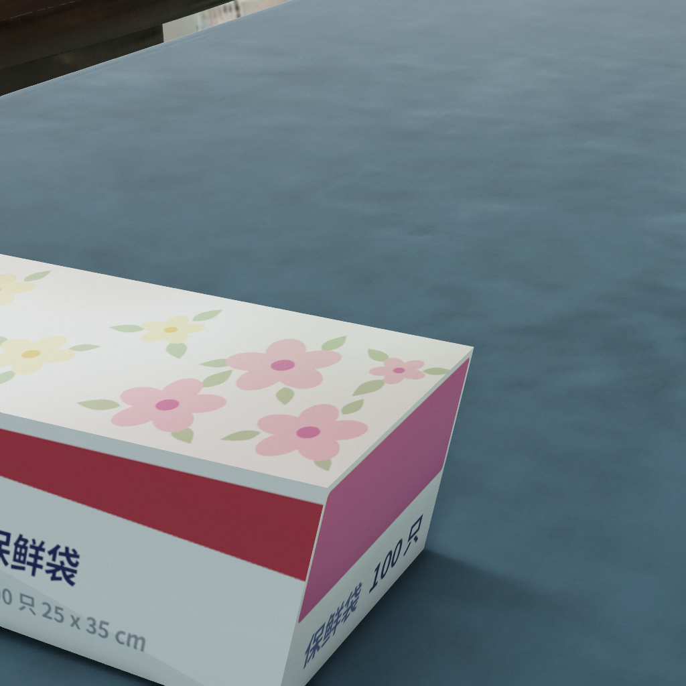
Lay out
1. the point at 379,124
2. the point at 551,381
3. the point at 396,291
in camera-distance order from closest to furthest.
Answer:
the point at 551,381
the point at 396,291
the point at 379,124

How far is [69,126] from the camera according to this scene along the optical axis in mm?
569

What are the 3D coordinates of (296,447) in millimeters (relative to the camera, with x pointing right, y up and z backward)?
(-8, -18, -258)

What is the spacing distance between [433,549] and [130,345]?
7.5cm

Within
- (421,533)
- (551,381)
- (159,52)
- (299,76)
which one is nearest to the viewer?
(421,533)

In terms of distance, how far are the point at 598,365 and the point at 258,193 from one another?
0.533 feet

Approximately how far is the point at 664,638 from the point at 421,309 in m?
0.15

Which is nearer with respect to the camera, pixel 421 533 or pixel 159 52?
pixel 421 533

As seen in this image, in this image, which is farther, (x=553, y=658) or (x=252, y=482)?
(x=553, y=658)

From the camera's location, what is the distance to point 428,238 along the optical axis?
45.7cm

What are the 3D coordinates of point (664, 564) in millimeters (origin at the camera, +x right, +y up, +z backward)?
(65, -45, -299)

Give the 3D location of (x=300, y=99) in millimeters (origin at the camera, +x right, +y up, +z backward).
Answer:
(-17, 98, -592)

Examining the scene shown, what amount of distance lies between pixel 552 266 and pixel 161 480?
20.4 centimetres

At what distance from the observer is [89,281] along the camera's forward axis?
32.5 cm

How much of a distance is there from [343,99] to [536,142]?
92 millimetres

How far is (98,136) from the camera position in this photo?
55.8 centimetres

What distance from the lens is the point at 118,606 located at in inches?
10.59

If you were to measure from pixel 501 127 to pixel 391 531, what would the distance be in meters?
0.30

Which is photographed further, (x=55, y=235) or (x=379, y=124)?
(x=379, y=124)

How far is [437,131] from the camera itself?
0.55 m

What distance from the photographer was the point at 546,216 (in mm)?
470

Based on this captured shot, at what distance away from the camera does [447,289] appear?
1.386 ft

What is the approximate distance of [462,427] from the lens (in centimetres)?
35.1
